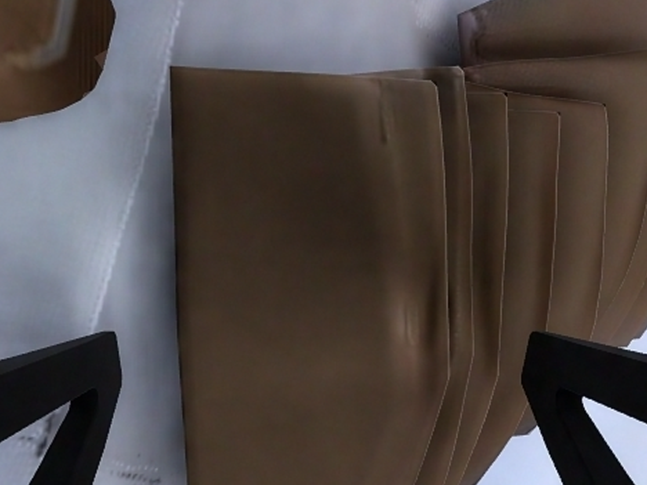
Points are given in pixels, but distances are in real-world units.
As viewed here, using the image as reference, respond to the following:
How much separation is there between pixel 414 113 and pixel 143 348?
0.290 feet

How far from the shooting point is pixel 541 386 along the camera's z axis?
114 mm

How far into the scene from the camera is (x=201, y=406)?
12.3 cm

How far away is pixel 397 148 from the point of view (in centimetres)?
10.8

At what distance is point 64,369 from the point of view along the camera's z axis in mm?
86

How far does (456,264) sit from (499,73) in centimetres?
6.2

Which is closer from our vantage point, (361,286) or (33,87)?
(33,87)

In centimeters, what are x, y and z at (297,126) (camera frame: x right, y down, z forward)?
(-0.6, -2.4, 10.7)

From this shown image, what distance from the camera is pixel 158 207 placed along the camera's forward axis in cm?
12.2

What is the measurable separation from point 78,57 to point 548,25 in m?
0.135

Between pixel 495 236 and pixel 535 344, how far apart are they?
3.1 cm

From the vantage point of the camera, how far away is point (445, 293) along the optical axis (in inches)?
4.71

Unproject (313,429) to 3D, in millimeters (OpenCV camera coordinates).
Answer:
(-3, 47, 126)

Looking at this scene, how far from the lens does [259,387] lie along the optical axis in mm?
123

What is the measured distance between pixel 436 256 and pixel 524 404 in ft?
0.275

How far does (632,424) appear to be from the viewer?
429 millimetres

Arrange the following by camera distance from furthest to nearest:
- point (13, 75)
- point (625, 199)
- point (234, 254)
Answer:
point (625, 199), point (234, 254), point (13, 75)

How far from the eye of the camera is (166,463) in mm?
144

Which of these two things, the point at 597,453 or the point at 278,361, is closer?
the point at 597,453

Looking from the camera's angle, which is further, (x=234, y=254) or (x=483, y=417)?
(x=483, y=417)

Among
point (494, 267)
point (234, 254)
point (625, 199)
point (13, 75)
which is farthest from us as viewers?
point (625, 199)

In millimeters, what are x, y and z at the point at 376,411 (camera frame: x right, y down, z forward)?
(13, 43, 128)

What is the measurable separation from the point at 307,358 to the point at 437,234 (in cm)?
4.2
